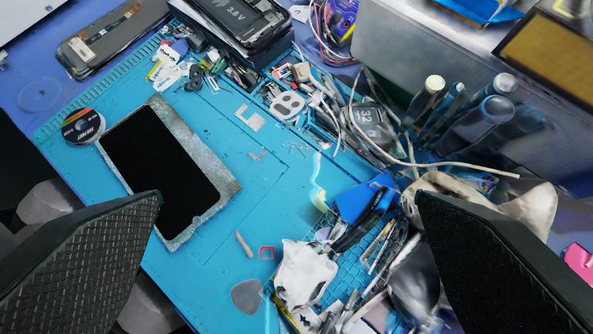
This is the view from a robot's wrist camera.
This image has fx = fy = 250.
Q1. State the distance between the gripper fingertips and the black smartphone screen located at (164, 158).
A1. 25.9 cm

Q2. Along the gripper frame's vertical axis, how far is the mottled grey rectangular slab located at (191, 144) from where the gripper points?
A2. Down by 8.0 cm

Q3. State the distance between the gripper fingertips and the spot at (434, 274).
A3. 21.3 cm

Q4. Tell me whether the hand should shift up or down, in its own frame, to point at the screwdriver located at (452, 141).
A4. Down

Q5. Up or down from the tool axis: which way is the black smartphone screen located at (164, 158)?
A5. Down

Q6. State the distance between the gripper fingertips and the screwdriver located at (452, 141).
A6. 16.8 cm

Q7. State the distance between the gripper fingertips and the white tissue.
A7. 16.9 cm

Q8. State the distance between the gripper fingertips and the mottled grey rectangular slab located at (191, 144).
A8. 25.0 cm

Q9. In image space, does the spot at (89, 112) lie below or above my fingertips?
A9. Above

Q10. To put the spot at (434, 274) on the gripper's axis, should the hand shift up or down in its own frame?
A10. Down

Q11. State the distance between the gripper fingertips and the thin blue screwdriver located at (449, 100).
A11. 18.3 cm

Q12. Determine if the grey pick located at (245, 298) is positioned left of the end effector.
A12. Yes

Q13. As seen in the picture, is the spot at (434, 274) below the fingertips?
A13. Yes

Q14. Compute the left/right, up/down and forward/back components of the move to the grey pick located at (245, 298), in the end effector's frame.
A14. Left by 4.6 cm, down by 19.1 cm, forward by 8.4 cm

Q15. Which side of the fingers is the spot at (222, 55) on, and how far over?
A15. Left by 9.6 cm

